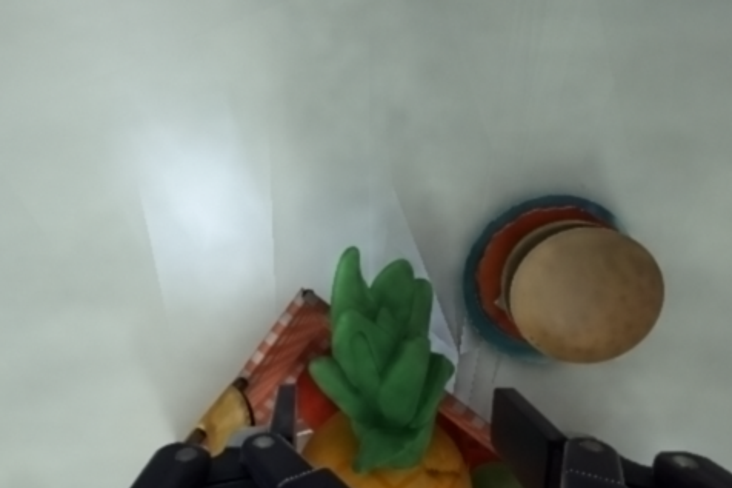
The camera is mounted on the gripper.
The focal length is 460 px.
What left-right shift would put the TCP in line with the toy hamburger at column 566, row 313, in m?
Answer:
right 0.091 m
Straight-line distance, gripper fingertips to the point at column 539, row 336, in m?
Answer:
approx. 0.102 m
What move in the gripper's own frame would carry the fingertips to the point at column 199, row 171, in m?
Answer:
left 0.096 m; up 0.088 m; forward 0.118 m
To aim at the point at column 20, row 31, where should the TCP go, across and up or down, in m?
Answer:
left 0.192 m; up 0.164 m
How much should the hand move up or down, in its own frame, to line up with the toy hamburger at column 566, row 313, in m?
Answer:
up 0.020 m
